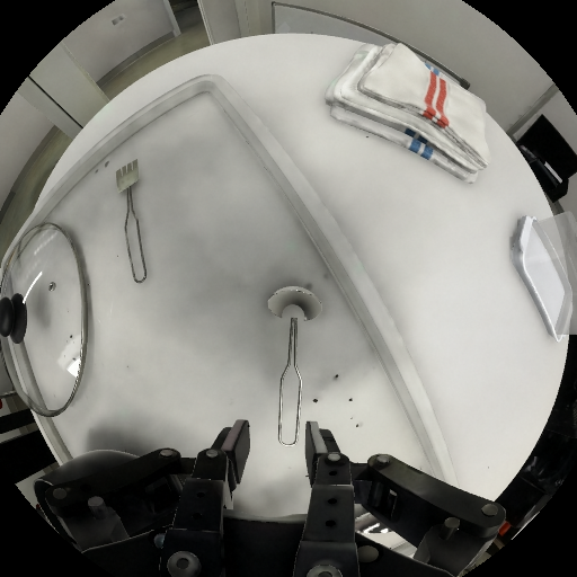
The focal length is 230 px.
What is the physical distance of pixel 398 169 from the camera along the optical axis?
0.19 m

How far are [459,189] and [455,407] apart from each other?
0.22 m

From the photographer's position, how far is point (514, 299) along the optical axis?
17.2 centimetres

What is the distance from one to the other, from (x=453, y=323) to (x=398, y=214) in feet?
0.37

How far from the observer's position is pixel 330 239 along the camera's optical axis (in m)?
0.15

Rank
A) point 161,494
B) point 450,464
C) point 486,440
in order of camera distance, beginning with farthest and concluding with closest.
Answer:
point 486,440
point 450,464
point 161,494

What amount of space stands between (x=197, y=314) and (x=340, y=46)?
428 millimetres

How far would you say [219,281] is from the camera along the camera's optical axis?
0.18 metres

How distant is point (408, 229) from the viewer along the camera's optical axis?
181 millimetres

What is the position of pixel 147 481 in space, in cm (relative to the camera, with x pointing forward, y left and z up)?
(4.9, 4.9, -6.6)

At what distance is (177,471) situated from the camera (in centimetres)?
6.2

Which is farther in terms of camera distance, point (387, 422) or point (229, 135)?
point (229, 135)

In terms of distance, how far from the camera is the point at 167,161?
0.19 m

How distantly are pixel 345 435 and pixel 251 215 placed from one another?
0.20m

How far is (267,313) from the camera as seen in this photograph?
0.17m

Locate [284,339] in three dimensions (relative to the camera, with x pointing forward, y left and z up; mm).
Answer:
(170, 3, -38)
